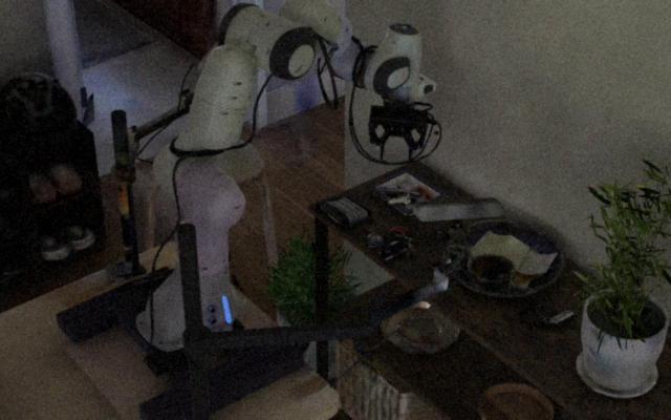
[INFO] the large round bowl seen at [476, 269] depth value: 2.90 m
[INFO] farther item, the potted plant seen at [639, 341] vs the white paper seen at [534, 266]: the white paper
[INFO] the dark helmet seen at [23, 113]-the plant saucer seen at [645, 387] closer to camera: the plant saucer
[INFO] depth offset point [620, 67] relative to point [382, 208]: -0.51 m
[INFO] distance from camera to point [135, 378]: 2.66 m
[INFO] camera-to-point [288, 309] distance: 3.57 m
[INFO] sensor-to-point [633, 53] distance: 2.57 m
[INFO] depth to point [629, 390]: 2.57 m
